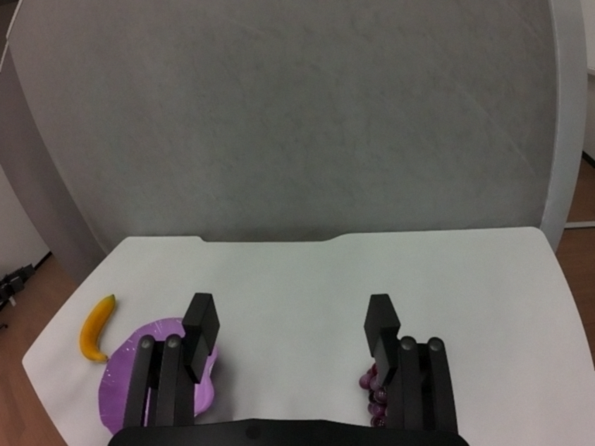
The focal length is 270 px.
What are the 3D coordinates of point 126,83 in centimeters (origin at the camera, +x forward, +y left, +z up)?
(47.8, 39.4, 32.3)

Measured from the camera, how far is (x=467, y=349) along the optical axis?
0.870 feet

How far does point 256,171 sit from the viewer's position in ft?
1.708

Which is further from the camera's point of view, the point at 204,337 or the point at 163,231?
the point at 163,231

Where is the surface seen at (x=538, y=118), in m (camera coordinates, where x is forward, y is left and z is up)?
(0.279, -0.377, 0.163)

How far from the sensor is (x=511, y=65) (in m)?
0.255

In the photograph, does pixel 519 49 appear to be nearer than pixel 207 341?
No

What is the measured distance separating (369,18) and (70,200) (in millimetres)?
1325

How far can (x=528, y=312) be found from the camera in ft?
0.860

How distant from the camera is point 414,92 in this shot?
342 millimetres

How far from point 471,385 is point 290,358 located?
23.8cm

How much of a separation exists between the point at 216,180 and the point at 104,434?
549 mm

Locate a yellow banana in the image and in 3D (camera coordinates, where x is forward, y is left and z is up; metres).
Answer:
(87,340), at (0.406, 0.437, -0.245)

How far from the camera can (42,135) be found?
72.4 cm

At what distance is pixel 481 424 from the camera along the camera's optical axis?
7.23 inches

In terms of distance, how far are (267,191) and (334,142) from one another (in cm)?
17.6

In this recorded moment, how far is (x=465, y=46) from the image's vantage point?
0.890 ft

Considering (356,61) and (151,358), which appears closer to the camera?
(151,358)
